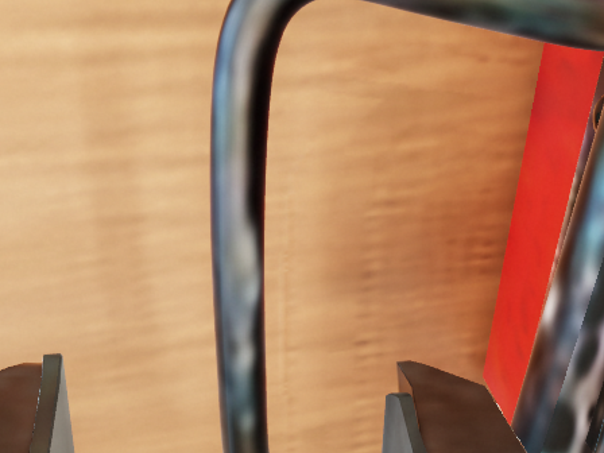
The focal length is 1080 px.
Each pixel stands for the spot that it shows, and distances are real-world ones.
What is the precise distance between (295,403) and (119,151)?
0.070 metres

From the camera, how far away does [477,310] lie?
0.714 feet

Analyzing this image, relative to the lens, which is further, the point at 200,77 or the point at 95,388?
the point at 95,388

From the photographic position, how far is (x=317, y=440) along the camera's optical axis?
0.747 feet

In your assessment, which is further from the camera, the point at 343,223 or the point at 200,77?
the point at 343,223

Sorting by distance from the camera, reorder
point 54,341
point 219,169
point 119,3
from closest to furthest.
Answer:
point 219,169, point 119,3, point 54,341

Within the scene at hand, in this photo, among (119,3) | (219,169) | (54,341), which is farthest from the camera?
(54,341)

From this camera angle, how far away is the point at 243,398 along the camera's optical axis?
0.154 metres

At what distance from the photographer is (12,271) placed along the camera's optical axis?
0.187 m

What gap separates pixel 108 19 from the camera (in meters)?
0.166

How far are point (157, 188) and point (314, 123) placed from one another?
0.095ft

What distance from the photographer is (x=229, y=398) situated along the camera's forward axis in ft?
0.508

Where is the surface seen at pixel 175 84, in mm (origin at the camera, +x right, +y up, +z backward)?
(-20, 23, -175)

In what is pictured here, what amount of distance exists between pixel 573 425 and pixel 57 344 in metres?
0.092

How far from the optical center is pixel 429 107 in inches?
7.42

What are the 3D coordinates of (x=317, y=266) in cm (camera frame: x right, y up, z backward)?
(0.3, -0.7, -20.2)

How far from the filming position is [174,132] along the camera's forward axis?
179mm

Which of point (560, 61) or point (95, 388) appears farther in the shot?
point (95, 388)

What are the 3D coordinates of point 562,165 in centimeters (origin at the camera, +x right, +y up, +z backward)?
(4.3, 1.0, -18.4)

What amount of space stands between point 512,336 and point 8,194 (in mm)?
99

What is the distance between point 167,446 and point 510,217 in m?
0.082

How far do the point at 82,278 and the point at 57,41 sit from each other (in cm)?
4.5

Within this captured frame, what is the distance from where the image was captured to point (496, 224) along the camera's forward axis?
0.206 metres
